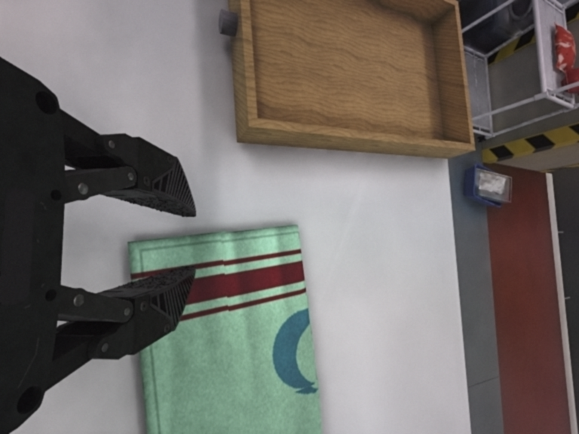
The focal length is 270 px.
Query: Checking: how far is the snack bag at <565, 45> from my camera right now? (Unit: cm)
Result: Maybe 126.6 centimeters.
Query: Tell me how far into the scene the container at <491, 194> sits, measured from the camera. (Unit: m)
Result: The depth is 1.661 meters.
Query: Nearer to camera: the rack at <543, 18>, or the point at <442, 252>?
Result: The point at <442, 252> is closest.
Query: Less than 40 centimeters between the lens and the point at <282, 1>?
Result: Yes.
